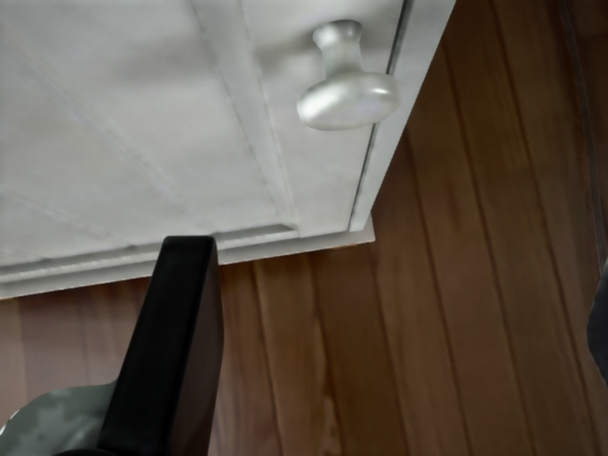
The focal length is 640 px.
Looking at this photo, what's the depth of the point at column 93, row 231? A rough figure will do.
The camera is 0.42 m from the point at column 93, row 231.
Looking at this photo, what's the depth of the point at column 118, row 25? A rough figure will do.
The camera is 0.16 m from the point at column 118, row 25.
Looking at this photo, what's the depth of the point at column 412, row 9? A rough figure will do.
The camera is 0.16 m from the point at column 412, row 9.
Looking at this photo, what's the depth of the point at column 593, row 209? A rough figure will do.
The camera is 0.60 m from the point at column 593, row 209.
